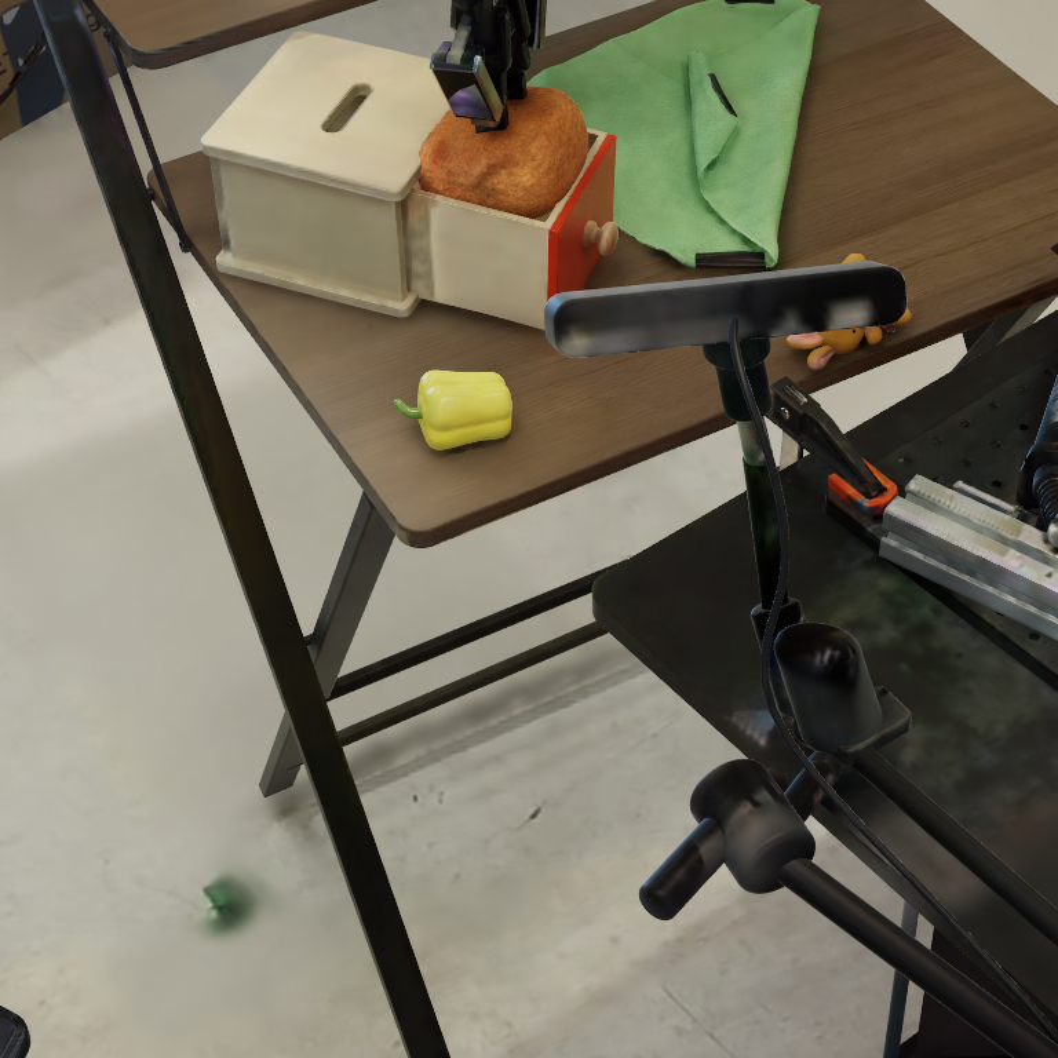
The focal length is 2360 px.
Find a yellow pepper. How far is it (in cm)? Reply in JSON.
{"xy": [486, 409], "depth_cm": 150.0}
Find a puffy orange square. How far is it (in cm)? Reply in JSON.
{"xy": [456, 156], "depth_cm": 154.2}
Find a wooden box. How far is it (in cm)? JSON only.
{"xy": [340, 219], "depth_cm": 158.2}
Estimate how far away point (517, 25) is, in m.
1.518
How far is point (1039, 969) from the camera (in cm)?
120.5
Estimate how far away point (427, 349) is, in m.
1.592
